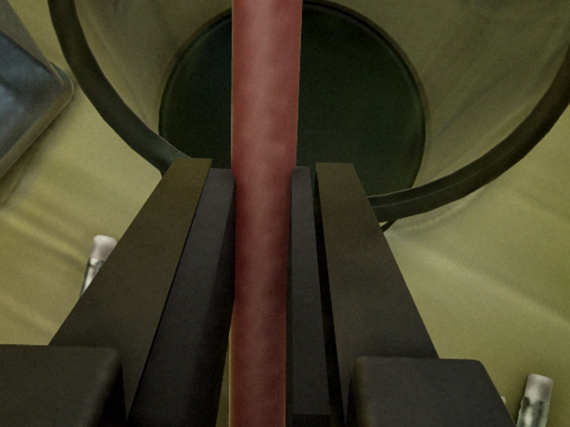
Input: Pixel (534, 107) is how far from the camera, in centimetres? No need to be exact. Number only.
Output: 11
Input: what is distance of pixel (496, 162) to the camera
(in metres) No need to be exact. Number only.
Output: 0.10
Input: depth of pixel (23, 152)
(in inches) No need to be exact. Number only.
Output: 8
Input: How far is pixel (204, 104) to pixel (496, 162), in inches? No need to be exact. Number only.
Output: 5
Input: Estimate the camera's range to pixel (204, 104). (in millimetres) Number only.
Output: 202
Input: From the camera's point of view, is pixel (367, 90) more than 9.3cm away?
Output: Yep
